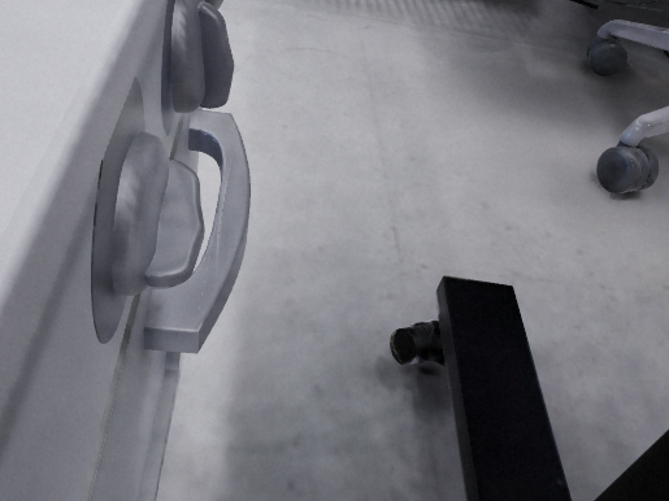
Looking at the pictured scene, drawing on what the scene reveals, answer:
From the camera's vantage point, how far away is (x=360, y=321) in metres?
0.642

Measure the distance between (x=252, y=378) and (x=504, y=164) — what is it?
51.7 centimetres

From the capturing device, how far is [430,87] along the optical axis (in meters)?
1.030

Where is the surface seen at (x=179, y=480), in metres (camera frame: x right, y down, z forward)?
(-0.117, 0.175, 0.490)

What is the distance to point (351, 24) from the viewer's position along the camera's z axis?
1.146 meters

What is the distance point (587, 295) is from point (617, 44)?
0.626 meters

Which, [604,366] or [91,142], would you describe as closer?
[91,142]

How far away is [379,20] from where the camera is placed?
118.4 centimetres

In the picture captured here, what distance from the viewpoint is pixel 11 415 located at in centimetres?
7.4

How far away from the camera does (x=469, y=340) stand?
1.777 feet

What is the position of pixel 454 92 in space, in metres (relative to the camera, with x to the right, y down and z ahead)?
(0.192, -0.255, 1.033)

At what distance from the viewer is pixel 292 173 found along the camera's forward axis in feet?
2.603

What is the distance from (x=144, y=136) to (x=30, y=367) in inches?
2.52

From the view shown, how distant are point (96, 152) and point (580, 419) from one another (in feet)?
2.010

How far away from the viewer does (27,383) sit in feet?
0.260

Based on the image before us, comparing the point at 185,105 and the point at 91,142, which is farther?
the point at 185,105
